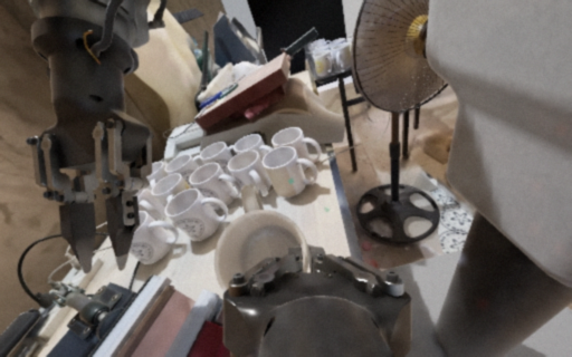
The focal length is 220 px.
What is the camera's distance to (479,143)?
23.9 centimetres

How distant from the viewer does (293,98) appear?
2.245ft

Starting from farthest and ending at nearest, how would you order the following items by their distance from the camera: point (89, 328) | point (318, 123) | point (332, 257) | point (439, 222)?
point (439, 222), point (318, 123), point (89, 328), point (332, 257)

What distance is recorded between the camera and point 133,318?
0.846 feet

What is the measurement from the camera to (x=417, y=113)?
1640 millimetres

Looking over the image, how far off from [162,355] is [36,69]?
97.6 cm

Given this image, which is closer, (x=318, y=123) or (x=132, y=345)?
(x=132, y=345)

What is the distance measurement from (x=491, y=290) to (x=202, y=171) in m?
0.626

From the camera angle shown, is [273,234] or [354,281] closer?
[354,281]

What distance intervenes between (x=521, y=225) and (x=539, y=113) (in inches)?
4.83

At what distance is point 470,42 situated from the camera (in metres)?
0.190

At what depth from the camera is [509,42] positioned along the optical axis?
159 millimetres

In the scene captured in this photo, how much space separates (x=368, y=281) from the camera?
0.358 ft

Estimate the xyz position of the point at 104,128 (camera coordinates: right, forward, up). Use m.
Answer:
(-0.142, 0.174, 0.039)

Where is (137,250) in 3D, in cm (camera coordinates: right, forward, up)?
(-32.4, 48.6, -15.8)

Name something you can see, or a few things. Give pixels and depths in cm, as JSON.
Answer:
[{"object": "white mug", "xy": [287, 173], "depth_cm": 49.9}, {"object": "electric fan", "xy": [381, 30], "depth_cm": 53.0}]

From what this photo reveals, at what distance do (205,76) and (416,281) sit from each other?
1.168 meters

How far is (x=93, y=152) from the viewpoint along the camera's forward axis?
180 millimetres
